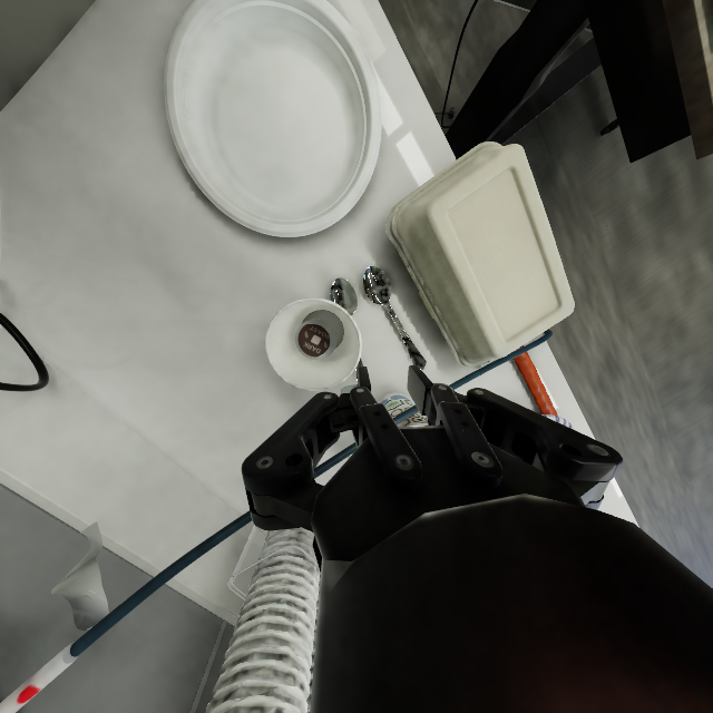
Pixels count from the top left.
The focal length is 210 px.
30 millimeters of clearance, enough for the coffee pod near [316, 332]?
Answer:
no
